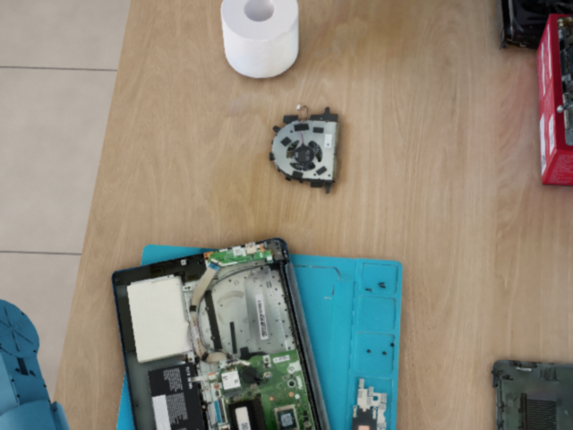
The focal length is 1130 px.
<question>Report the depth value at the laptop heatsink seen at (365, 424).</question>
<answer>4.6 ft from the camera.</answer>
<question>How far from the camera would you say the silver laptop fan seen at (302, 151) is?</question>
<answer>It's about 5.2 ft away.</answer>
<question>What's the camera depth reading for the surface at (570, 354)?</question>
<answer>It's about 4.8 ft away.</answer>
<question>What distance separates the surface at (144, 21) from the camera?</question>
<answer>It's 5.5 ft away.</answer>
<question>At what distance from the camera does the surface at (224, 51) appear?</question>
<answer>The camera is 5.4 ft from the surface at (224, 51).</answer>
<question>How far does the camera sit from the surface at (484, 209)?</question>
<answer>5.1 ft.</answer>
